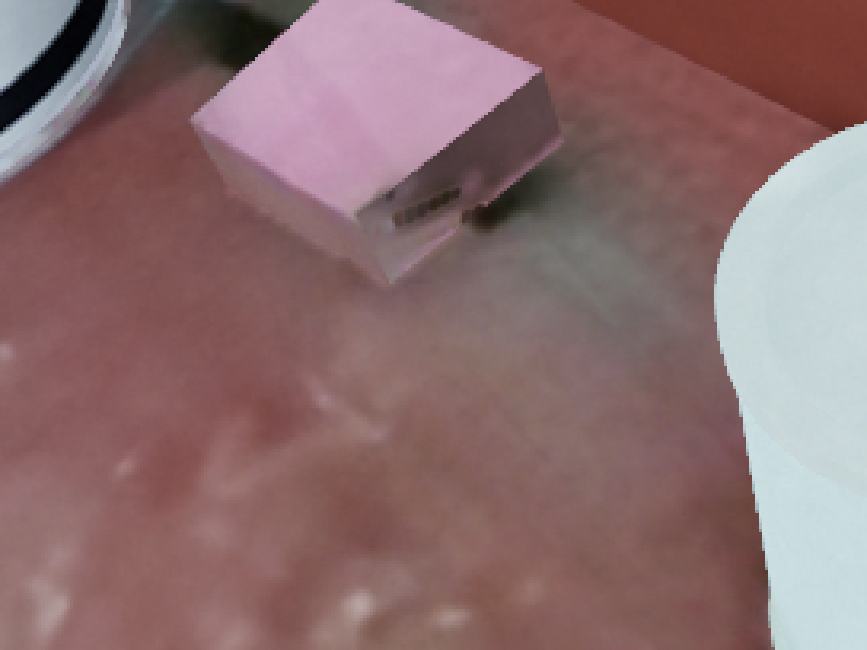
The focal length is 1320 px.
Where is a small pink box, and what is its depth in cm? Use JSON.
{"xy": [387, 125], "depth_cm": 25.6}
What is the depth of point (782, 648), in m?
0.193
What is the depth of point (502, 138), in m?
0.259
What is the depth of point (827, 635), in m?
0.161
